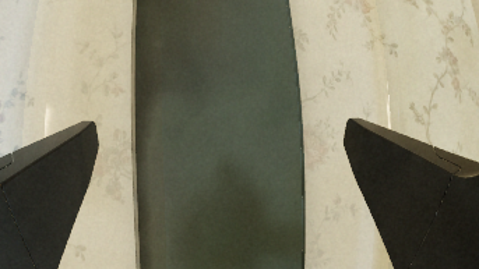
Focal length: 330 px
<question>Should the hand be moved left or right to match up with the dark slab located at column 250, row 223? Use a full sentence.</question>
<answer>To grasp the dark slab located at column 250, row 223, the jaws have to slide right.</answer>
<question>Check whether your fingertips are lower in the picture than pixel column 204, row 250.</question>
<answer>No.</answer>
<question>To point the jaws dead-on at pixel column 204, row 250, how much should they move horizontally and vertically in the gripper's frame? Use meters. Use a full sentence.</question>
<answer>The alignment correction needed for pixel column 204, row 250 in the gripper's own frame is 0.005 m left and 0.132 m down.</answer>
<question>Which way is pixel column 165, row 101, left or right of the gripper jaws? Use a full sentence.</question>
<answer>To line up with pixel column 165, row 101, the gripper must shift left.</answer>
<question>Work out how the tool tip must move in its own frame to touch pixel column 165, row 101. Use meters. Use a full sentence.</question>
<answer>Measured from the fingertips in the tool frame, pixel column 165, row 101 lies 0.033 m left, 0.037 m down and 0.117 m forward.</answer>
